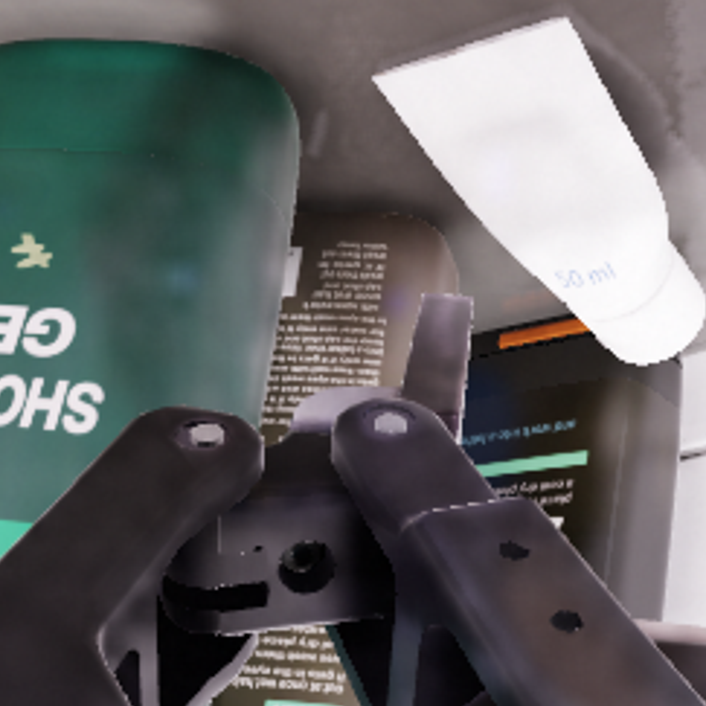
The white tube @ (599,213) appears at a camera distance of 9.5 inches.
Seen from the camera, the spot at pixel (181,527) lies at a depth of 4.2 inches.
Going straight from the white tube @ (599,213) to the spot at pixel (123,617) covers 6.6 inches.
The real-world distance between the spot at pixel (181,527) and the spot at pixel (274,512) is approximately 0.5 inches.
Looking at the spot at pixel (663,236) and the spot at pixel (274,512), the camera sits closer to the spot at pixel (274,512).
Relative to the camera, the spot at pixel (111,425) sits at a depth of 8.0 inches.
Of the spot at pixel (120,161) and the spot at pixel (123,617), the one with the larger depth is the spot at pixel (120,161).
